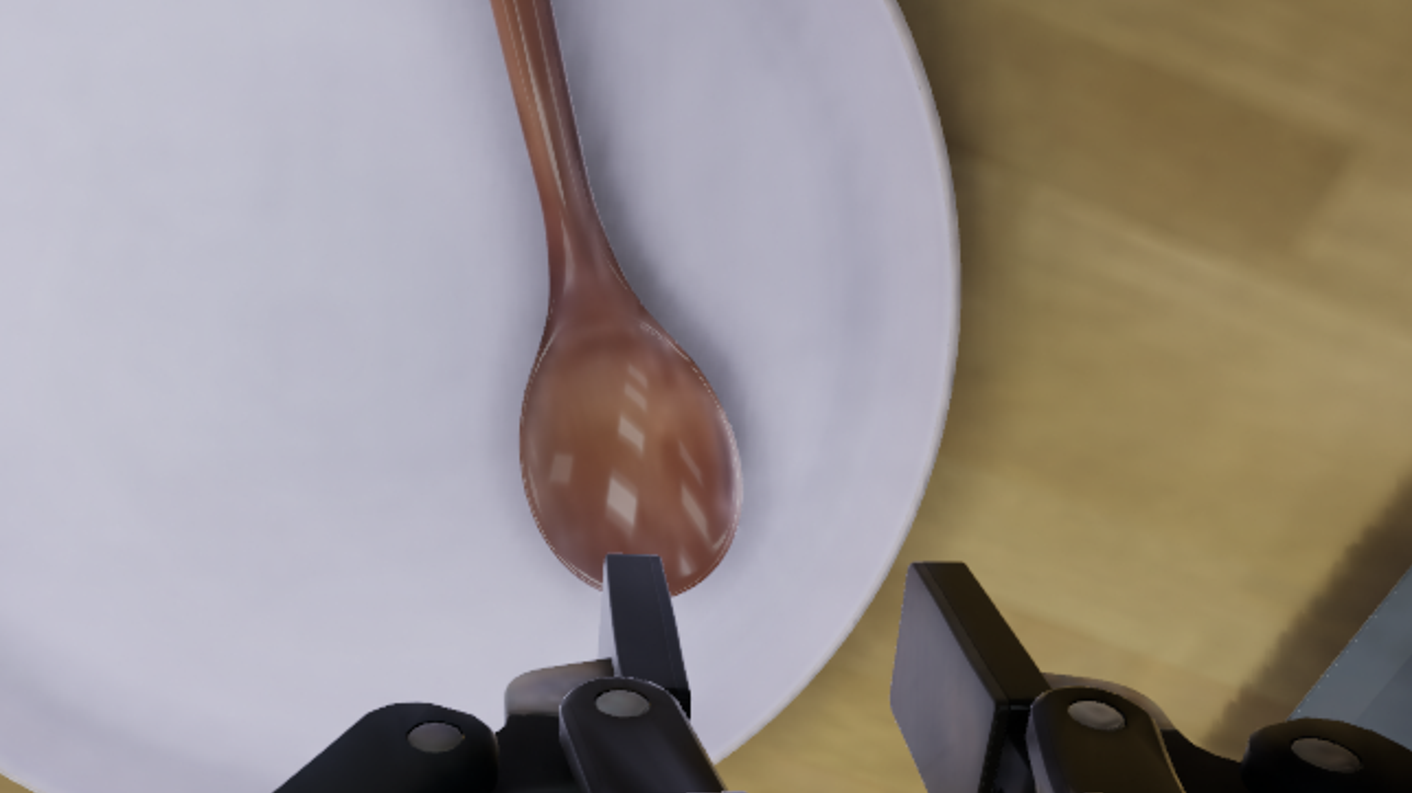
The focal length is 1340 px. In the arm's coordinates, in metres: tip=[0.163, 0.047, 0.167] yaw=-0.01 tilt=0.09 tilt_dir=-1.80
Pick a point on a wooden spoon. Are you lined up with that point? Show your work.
Wooden spoon: at (610, 439)
Where the gripper would land: (708, 350)
Error right in the image: about -0.019 m
Error up in the image: about -0.019 m
Image right, in the arm's axes = (cos(yaw), sin(yaw)) = (cos(-0.01), sin(-0.01)) = (1.000, -0.010)
Image up, in the arm's axes = (-sin(yaw), cos(yaw)) = (0.010, 1.000)
Move = error right * image right + error up * image up = -0.019 * (1.000, -0.010) + (-0.019) * (0.010, 1.000) = (-0.019, -0.019) m
Goal = tip + move = (0.163, 0.047) + (-0.019, -0.019) = (0.144, 0.028) m
Distance to move = sqrt((-0.019)^2 + (-0.019)^2) = 0.027 m
Lined up (within 0.02 m)? 0.027 >= 0.02, so no
